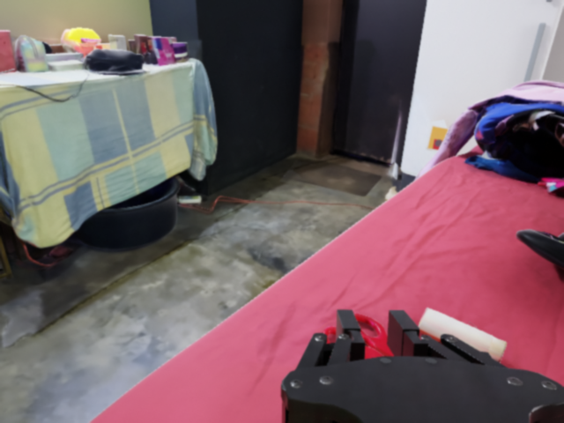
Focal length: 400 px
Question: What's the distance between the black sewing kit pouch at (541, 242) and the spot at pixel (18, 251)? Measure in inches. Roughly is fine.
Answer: ~78 inches

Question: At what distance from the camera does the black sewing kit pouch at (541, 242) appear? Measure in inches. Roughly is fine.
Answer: I'd say 13 inches.

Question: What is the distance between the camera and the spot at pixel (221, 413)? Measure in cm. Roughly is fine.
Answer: Roughly 28 centimetres from the viewpoint.

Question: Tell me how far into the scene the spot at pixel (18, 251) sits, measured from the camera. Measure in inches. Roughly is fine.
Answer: Close to 69 inches.

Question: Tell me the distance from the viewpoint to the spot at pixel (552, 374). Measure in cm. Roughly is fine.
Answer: Roughly 31 centimetres.

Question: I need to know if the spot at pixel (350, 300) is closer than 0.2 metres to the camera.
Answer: no

